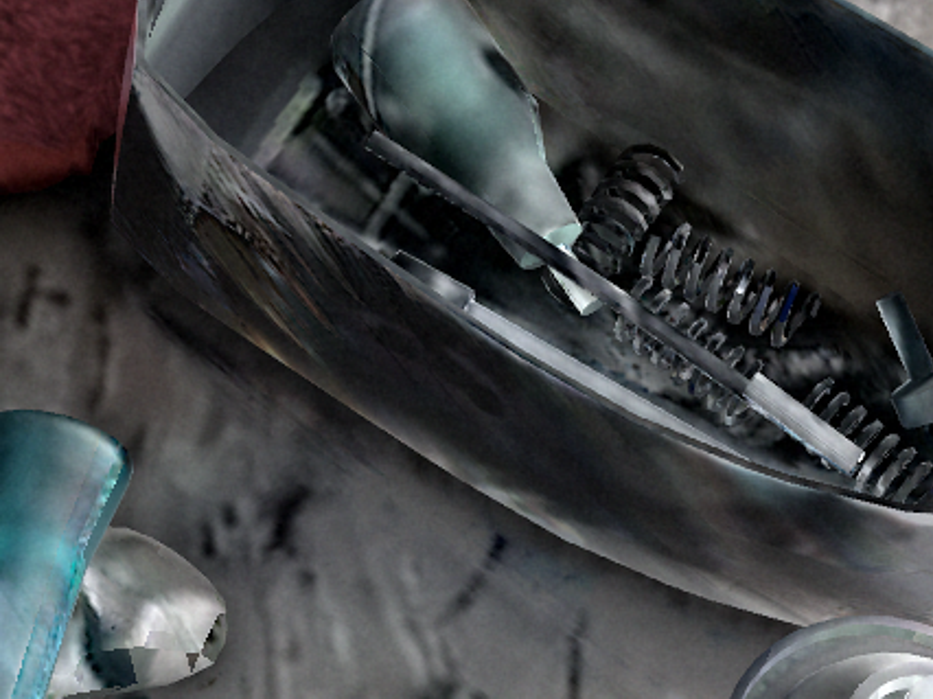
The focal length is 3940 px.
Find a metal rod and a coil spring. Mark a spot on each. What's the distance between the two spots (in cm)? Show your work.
Metal rod: pixel (767, 393), depth: about 94.8 cm
Coil spring: pixel (901, 459), depth: about 95.3 cm
Difference across the image: about 3.6 cm
Depth difference = 95.3 - 94.8 = 0.5 cm
Total distance = sqrt(difference across the image^2 + depth difference^2) = sqrt(3.6^2 + 0.5^2) = 3.6 cm
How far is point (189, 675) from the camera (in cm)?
91.1
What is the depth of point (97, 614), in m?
0.896
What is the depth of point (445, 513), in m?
0.947
